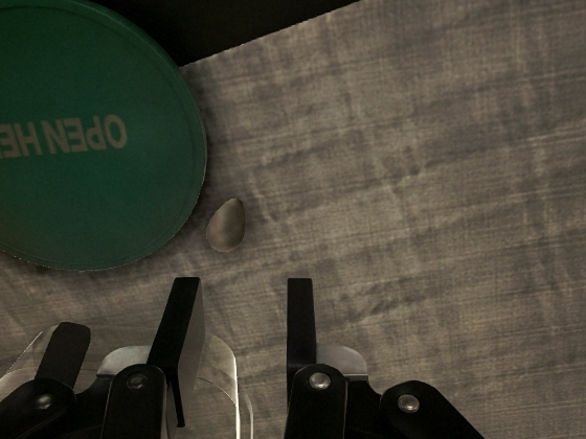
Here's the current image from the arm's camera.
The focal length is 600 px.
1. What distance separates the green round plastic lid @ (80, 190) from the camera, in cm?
~18.7 centimeters.
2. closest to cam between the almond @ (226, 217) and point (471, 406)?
The almond @ (226, 217).
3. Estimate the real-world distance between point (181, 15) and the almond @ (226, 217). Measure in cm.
~6.1 centimeters.
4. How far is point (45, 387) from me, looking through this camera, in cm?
~12.8 centimeters.
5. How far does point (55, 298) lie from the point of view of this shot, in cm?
~21.5 centimeters.
